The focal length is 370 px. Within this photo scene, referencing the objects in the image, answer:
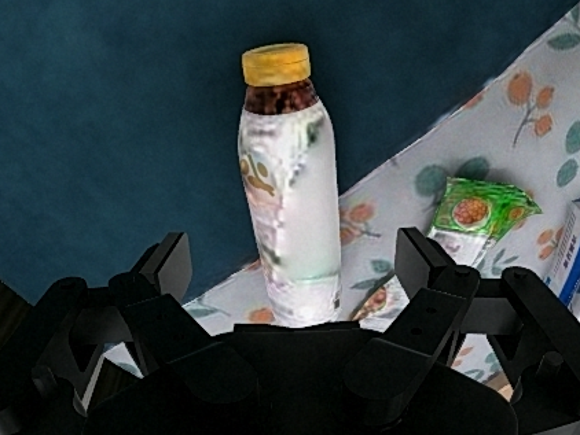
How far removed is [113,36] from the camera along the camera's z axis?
209 mm

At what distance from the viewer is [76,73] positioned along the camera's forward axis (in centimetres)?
22.1

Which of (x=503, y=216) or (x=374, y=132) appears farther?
(x=503, y=216)

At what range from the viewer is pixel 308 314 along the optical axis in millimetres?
277

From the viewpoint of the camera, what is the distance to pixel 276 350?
0.079m

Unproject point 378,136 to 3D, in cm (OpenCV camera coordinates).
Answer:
(6.6, -5.9, 26.2)

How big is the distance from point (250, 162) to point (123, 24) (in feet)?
0.434

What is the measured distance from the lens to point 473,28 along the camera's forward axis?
0.215 m

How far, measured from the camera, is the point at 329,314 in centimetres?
28.5

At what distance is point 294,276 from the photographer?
0.253 metres

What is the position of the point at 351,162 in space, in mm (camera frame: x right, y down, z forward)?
(46, -41, 273)

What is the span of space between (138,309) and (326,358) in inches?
1.77

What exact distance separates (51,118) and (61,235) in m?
0.119

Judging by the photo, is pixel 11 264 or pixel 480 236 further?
pixel 11 264

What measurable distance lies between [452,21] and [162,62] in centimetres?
20.7

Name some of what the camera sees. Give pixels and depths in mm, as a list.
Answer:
- green snack bag (495,205): 280 mm
- white bottle (297,229): 229 mm

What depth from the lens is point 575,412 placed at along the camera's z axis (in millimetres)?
54

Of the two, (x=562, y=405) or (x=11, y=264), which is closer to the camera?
(x=562, y=405)
